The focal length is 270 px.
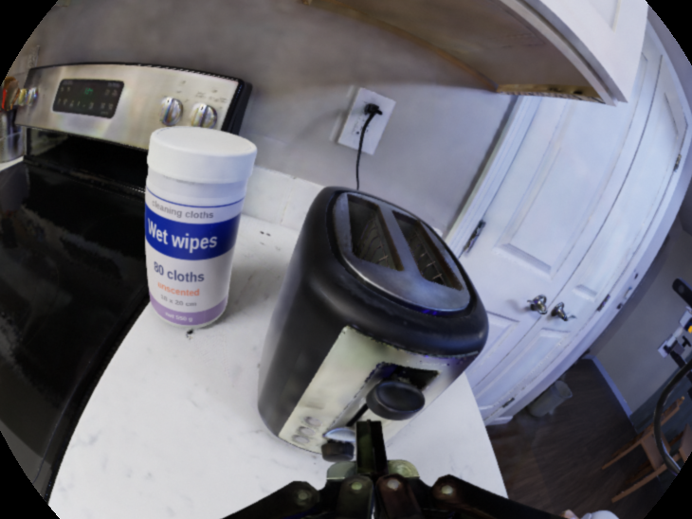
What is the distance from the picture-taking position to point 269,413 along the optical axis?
199mm

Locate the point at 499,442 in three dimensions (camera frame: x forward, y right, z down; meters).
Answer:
(1.235, 0.962, 1.166)

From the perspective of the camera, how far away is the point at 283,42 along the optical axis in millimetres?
396

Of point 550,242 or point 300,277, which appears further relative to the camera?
point 550,242

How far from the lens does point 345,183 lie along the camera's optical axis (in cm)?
56.0

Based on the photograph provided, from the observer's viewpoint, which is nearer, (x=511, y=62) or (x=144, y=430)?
(x=144, y=430)

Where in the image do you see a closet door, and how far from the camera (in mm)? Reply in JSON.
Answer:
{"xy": [531, 358], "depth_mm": 939}

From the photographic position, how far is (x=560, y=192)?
0.557 m

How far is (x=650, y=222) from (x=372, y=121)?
50.32 inches

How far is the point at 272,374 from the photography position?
0.608 ft

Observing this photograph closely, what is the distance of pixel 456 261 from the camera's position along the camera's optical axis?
0.235 meters

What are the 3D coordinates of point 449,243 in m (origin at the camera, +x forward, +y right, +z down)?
(0.623, 0.253, -0.038)

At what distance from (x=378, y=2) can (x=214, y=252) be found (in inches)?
18.16

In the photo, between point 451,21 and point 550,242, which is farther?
point 550,242

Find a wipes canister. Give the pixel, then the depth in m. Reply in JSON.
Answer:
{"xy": [188, 171], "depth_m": 0.182}

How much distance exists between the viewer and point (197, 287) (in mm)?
251

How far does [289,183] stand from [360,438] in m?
0.505

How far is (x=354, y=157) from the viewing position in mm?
531

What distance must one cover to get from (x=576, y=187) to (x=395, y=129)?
1.820ft

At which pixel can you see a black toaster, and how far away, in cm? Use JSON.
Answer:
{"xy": [379, 354], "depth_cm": 13.2}
